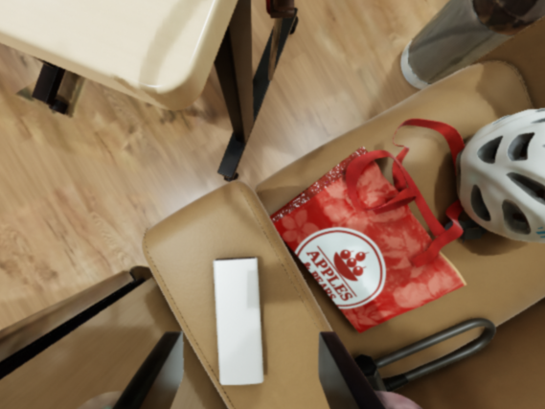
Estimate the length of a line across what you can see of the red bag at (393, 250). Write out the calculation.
Actual size ≈ 28.9 cm
Edges: (331, 168), (432, 300)
Apparent size = √((432 - 331)² + (300 - 168)²) = 166 px
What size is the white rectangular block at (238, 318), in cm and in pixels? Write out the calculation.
Actual size ≈ 9.3 cm
Edges: (235, 257), (242, 384)
Apparent size = √((242 - 235)² + (384 - 257)²) = 127 px
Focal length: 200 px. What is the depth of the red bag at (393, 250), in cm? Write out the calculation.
Distance from the camera = focal length · actual size / apparent size = 200 · 28.9 / 166 = 34.8 cm
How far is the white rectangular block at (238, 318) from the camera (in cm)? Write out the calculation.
Distance from the camera = focal length · actual size / apparent size = 200 · 9.3 / 127 = 14.6 cm
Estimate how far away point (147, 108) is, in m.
0.831
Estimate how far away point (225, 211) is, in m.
0.157
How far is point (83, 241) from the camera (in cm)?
84.9
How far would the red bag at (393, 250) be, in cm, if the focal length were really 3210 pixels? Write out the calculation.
Distance from the camera = focal length · actual size / apparent size = 3210 · 28.9 / 166 = 558.8 cm
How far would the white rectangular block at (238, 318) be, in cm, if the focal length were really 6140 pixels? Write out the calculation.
Distance from the camera = focal length · actual size / apparent size = 6140 · 9.3 / 127 = 449.6 cm
